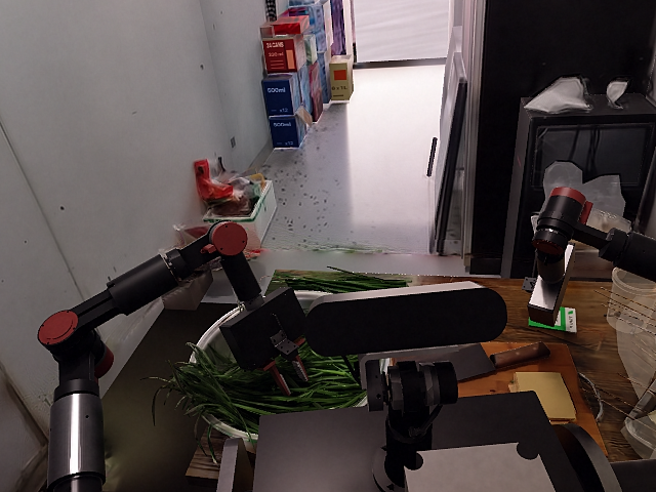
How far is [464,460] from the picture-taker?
0.205 meters

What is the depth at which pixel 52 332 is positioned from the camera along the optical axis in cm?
73.4

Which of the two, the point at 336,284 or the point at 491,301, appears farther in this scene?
the point at 336,284

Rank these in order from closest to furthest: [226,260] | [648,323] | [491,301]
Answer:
[491,301] → [226,260] → [648,323]

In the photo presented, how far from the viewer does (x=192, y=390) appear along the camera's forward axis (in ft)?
2.866

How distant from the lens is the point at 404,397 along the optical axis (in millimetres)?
387

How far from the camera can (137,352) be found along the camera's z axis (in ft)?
7.245

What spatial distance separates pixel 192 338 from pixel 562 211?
1824 mm

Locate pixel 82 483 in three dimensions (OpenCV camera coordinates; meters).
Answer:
(-0.299, 0.289, 0.613)

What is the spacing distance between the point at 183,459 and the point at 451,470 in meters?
1.746

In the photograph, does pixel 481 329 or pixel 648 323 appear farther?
pixel 648 323

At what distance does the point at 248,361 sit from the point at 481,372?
0.452 meters

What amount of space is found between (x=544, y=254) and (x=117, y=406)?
1.746 m

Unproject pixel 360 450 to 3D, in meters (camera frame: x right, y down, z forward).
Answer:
(0.031, 0.199, 0.489)

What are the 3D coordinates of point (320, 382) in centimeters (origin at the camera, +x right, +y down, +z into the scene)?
(-1.4, 24.9, 91.5)

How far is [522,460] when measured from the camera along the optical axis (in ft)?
0.666

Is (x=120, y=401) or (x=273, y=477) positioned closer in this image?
(x=273, y=477)

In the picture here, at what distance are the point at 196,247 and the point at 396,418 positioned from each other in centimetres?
49.8

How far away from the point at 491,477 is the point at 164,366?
6.904 feet

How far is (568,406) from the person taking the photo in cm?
87.7

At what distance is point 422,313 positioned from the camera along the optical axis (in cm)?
38.3

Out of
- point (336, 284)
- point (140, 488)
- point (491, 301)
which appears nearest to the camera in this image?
point (491, 301)

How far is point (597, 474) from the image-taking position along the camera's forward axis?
18.15 inches
